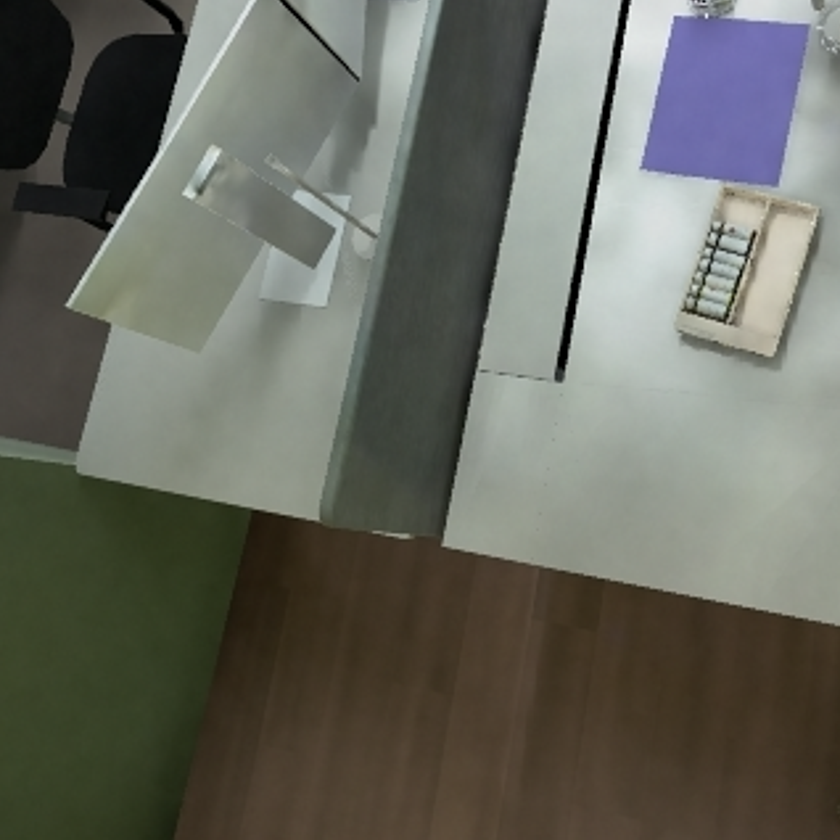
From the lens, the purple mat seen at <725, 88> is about 1.94 meters away.
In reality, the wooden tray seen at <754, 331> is 0.19 meters wide.
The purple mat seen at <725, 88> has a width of 0.25 meters.
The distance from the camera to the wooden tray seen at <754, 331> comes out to 1.82 meters.
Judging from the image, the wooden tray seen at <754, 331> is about 0.28 meters long.
